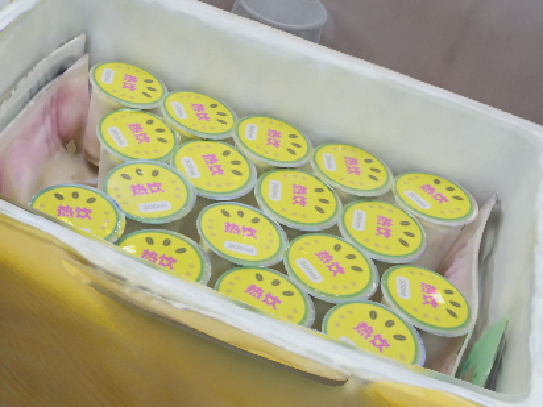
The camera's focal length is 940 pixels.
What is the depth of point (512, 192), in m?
1.006
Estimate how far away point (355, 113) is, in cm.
104.6
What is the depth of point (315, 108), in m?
1.060
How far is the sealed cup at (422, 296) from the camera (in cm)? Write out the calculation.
Physical size ≈ 8.7 cm
Opposite edges: (400, 264), (451, 340)
Size in pixels = √((451 − 400)² + (340 − 264)²) = 92 px
Depth = focal length × physical size ÷ size in pixels = 940 × 8.7 ÷ 92 = 88.9 cm
